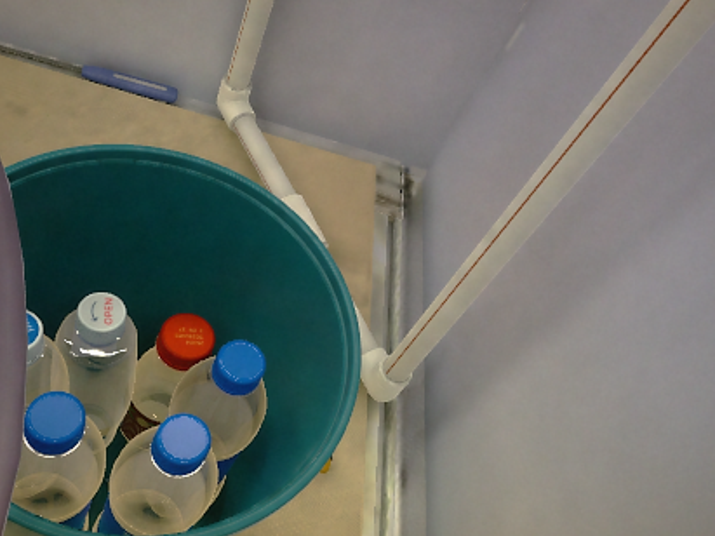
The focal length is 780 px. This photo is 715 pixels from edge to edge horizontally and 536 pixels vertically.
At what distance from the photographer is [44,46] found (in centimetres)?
87.7

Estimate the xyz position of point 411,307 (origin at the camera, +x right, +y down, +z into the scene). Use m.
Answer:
(0.061, 0.044, 0.880)

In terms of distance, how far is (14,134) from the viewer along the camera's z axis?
0.792 meters

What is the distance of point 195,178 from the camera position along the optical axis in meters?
0.501

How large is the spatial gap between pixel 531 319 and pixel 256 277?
23.6 cm

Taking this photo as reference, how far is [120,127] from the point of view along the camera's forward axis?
84.6cm

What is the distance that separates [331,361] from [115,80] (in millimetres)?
551

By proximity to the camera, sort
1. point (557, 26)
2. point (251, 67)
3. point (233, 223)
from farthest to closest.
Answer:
point (251, 67) > point (557, 26) > point (233, 223)

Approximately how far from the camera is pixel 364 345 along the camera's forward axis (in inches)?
30.09

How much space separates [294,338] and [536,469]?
20.6 cm

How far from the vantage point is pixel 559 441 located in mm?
558

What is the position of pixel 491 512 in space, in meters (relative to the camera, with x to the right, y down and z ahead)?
(0.107, 0.195, 0.626)

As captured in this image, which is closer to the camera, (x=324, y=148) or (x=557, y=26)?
(x=557, y=26)

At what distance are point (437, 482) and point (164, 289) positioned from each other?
12.75 inches

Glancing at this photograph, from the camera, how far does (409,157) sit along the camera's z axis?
99.2 cm

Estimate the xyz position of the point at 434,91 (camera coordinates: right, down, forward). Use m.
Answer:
(0.088, -0.204, 0.904)

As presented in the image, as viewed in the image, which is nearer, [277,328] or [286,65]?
[277,328]

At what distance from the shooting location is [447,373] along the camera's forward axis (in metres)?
0.775

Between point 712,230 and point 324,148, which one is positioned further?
point 324,148

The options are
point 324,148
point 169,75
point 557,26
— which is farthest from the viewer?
point 324,148

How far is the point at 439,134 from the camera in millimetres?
958

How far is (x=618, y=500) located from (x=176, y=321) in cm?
31.8

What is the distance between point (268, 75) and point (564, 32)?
34.4 centimetres
